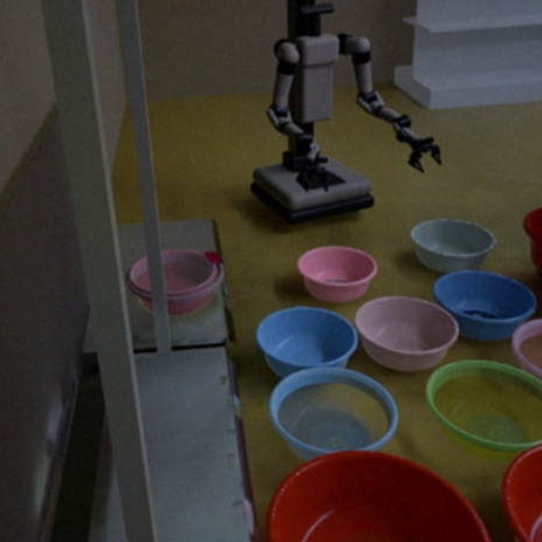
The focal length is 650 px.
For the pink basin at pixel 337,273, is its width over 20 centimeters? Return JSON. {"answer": true}
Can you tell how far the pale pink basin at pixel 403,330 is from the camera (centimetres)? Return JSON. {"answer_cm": 243}
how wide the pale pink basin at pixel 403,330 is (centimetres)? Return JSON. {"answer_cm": 33}
